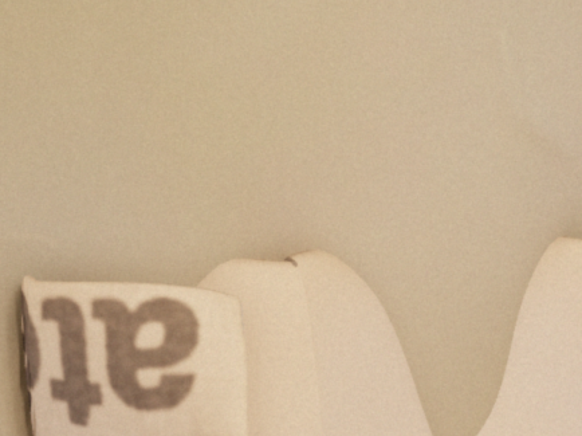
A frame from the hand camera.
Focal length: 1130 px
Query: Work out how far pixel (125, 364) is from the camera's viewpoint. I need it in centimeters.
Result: 15.9 centimeters
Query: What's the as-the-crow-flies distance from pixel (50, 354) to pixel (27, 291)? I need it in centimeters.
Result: 1.0 centimeters
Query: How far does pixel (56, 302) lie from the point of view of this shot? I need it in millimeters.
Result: 163 millimeters
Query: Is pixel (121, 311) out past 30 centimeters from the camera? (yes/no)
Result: No
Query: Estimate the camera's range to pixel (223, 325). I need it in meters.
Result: 0.158 meters
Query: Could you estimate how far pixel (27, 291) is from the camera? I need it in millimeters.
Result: 168 millimeters
